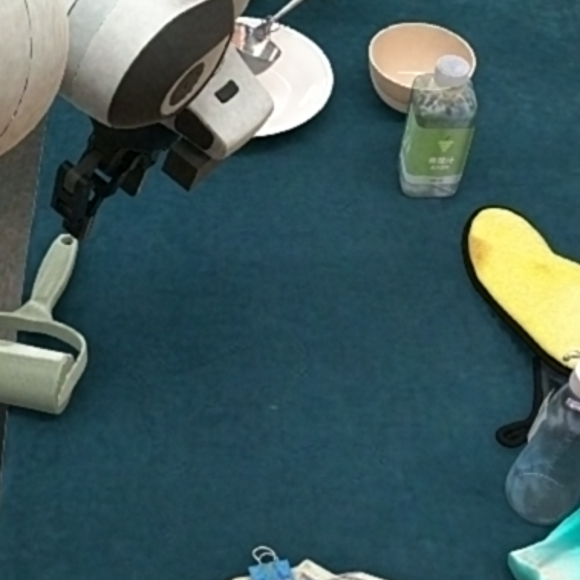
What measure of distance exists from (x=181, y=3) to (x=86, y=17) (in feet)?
0.180

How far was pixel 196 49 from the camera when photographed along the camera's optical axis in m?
0.657

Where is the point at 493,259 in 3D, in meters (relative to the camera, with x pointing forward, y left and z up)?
(1.137, -0.199, 0.030)

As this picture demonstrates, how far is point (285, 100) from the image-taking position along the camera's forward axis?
128.2cm

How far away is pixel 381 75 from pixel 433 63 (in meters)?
0.109

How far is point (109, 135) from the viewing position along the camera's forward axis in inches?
32.30

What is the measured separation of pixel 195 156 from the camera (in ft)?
2.570

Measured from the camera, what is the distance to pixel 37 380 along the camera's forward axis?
964 mm

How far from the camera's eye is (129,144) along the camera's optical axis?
0.822m

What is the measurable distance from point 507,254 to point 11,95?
31.05 inches

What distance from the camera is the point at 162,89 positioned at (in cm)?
65.5

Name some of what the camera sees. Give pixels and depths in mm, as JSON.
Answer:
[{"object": "silver metal ladle", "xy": [254, 51], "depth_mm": 1256}, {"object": "clear bottle", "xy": [563, 459], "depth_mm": 896}]

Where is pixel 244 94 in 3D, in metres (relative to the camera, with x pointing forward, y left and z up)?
(0.792, 0.032, 0.135)

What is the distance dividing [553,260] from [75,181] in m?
0.520

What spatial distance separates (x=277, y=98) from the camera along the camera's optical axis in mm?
1283
